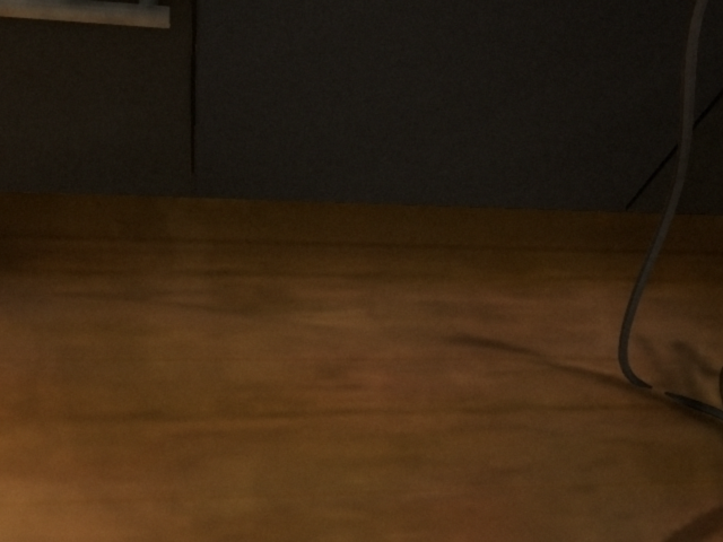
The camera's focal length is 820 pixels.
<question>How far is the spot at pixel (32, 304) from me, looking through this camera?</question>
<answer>~71.1 cm</answer>
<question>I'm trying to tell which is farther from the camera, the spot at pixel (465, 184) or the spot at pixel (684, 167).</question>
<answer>The spot at pixel (465, 184)</answer>
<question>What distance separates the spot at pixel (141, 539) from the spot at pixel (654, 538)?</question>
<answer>~42.9 cm</answer>
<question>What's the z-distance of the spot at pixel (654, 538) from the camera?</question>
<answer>~71.2 cm</answer>
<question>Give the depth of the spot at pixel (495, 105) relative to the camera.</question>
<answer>~59.6 cm</answer>
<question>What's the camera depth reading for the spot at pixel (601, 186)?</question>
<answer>~70.2 cm</answer>
